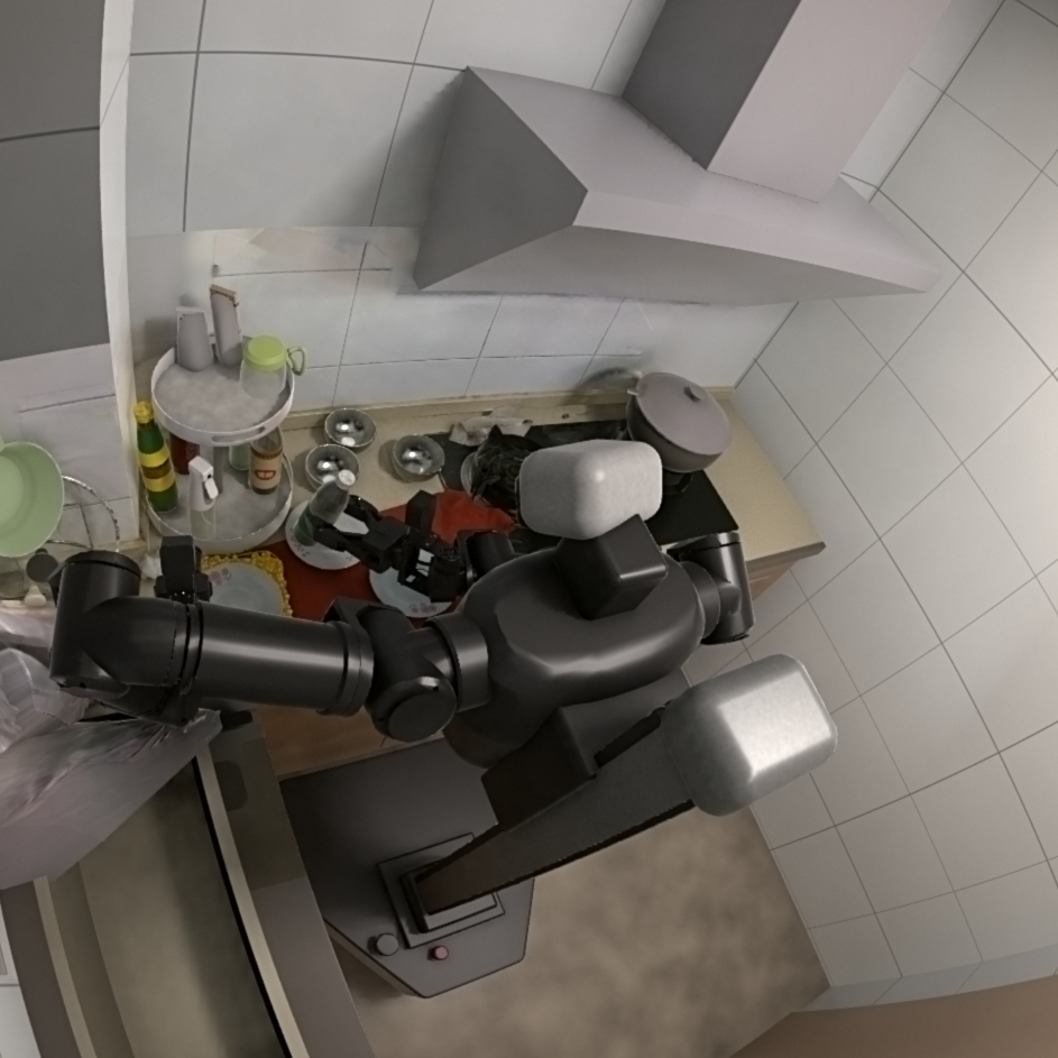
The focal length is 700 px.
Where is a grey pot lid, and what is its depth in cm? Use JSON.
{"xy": [707, 422], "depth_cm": 155.9}
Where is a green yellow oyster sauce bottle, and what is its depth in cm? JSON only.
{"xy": [164, 485], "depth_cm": 116.0}
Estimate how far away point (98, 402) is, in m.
0.87
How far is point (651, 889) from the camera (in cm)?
196.1
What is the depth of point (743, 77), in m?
0.81
